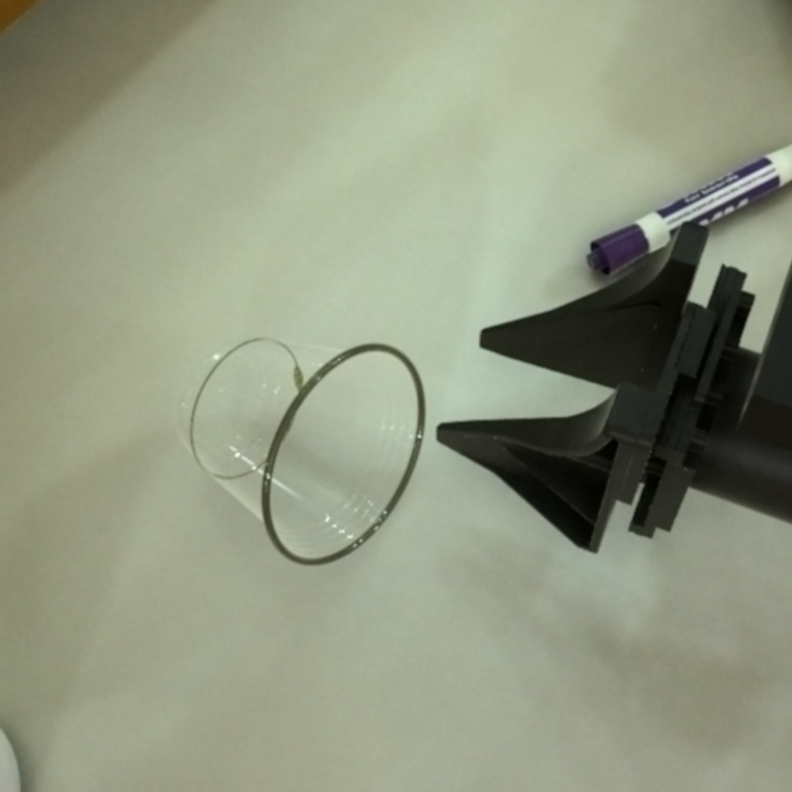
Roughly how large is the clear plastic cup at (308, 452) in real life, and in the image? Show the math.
Actual size ≈ 9.8 cm
Edges: (186, 448), (418, 457)
Apparent size = √((418 − 186)² + (457 − 448)²) = 232 px
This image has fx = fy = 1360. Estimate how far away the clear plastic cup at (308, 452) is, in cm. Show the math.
Distance from the camera = focal length × actual size / apparent size = 1360 × 9.8 / 232 = 57.4 cm
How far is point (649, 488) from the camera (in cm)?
53.6
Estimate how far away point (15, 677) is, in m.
0.560
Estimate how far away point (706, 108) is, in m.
0.695
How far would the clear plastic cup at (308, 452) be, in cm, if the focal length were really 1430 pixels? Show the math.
Distance from the camera = focal length × actual size / apparent size = 1430 × 9.8 / 232 = 60.4 cm
